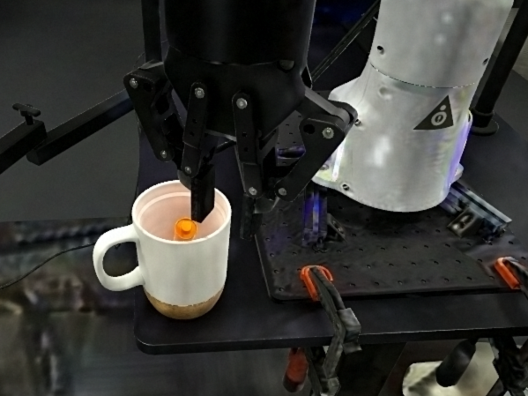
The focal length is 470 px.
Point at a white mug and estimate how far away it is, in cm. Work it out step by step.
Pixel: (195, 281)
Endpoints: (105, 232), (227, 261)
Span in the image = √((227 - 105)² + (261 - 232)²) = 125 px
Real span ≈ 11.4 cm
Distance = focal length × real span / span in the image = 470 × 11.4 / 125 = 42.9 cm
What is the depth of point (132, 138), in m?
2.112
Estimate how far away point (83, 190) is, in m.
1.835
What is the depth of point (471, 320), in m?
0.472
